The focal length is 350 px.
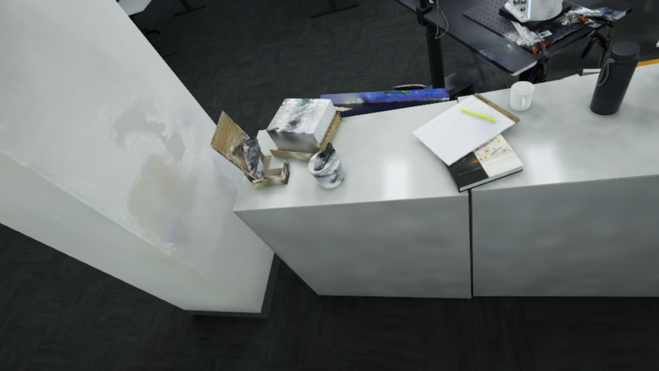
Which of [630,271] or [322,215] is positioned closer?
[322,215]

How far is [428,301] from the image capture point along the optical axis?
2.009 meters

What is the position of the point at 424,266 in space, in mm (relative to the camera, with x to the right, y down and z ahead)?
(454, 386, 1665)

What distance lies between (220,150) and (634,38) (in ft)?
10.334

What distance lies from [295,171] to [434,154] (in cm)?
56.3

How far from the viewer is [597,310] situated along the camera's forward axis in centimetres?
172.8

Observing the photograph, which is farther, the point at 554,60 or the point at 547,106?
the point at 554,60

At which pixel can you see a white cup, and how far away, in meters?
(521,88), 1.271 meters

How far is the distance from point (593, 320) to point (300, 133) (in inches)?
66.54

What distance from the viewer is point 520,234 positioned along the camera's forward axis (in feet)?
4.424

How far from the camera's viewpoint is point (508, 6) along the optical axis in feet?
4.884

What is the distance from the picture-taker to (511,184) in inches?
44.05

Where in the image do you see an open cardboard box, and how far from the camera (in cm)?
(228, 142), 137.3 cm

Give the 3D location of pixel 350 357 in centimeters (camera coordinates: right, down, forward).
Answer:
(11.8, 97.1, 197.3)

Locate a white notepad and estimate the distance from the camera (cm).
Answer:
(454, 142), 124.4 cm

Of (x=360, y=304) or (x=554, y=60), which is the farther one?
(x=554, y=60)

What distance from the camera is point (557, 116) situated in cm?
121.1

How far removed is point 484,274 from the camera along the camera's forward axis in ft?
5.556

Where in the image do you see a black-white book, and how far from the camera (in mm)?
(478, 165), 1166 mm

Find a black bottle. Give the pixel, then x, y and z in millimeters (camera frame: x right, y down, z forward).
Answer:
(602, 103), at (881, -265, 1124)

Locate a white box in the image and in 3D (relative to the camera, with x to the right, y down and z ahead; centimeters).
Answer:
[302, 116], at (-11.5, -29.1, 146.5)

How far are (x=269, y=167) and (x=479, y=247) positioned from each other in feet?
3.148

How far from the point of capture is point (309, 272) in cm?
193.4
